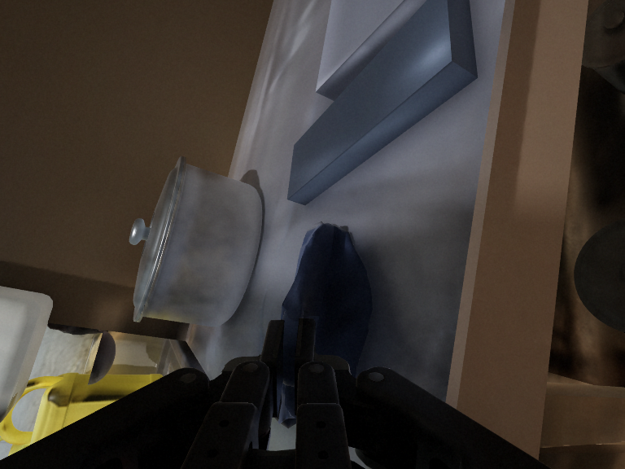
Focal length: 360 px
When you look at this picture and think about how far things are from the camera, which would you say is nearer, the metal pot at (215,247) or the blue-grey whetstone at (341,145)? the blue-grey whetstone
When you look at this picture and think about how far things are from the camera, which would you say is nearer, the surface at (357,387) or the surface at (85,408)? the surface at (357,387)
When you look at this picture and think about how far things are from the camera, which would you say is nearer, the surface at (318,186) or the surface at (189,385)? the surface at (189,385)
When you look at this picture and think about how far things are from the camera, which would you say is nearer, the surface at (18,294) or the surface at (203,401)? the surface at (203,401)
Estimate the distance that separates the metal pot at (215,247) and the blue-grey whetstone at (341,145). 16.8 centimetres
